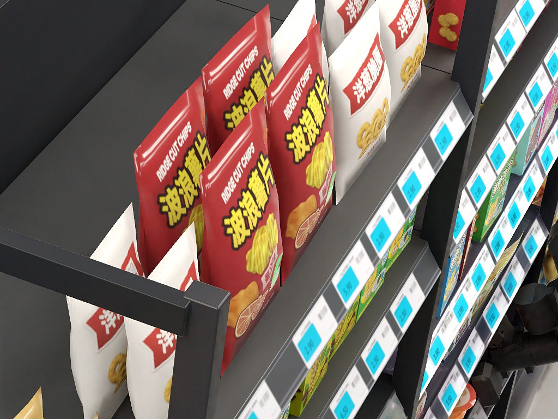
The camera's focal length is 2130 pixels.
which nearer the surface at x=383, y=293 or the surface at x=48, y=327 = surface at x=48, y=327
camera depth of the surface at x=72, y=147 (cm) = 223
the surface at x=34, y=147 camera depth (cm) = 220
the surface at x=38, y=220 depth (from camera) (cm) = 212
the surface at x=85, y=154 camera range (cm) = 222
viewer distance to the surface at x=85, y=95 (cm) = 229
